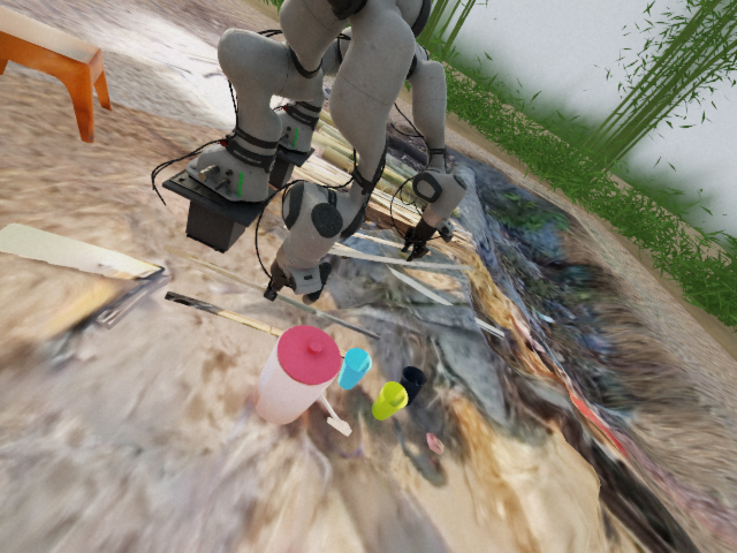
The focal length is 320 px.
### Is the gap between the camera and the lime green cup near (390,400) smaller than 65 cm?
no

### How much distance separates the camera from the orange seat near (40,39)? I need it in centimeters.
about 92.8 cm

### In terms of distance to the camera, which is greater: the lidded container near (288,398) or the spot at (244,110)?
the spot at (244,110)

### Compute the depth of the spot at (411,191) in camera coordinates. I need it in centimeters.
about 201.1 cm

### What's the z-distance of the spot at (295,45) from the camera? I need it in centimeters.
about 64.5 cm

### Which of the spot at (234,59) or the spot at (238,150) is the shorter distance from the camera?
the spot at (234,59)

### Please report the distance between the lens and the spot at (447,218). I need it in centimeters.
about 113.2 cm

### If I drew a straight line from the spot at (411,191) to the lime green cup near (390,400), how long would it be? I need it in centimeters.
about 146.4 cm

